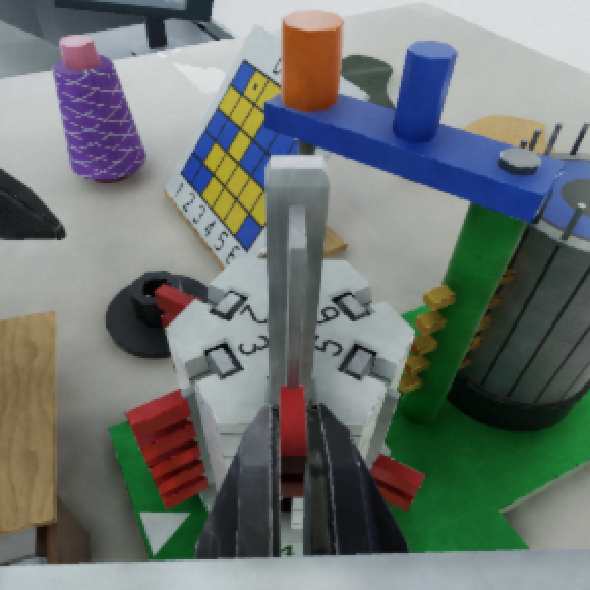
Any idea how far the purple cone at pixel (112, 151) is from the model machine at pixel (527, 407) (cm)? Just the number.
=> 35.7
I'm wondering whether the purple cone is less wide than 3 centimetres.
=> Nope.
So how far away from us is the model machine at pixel (527, 407) in this picture (cm)? Just the number.
=> 23.9
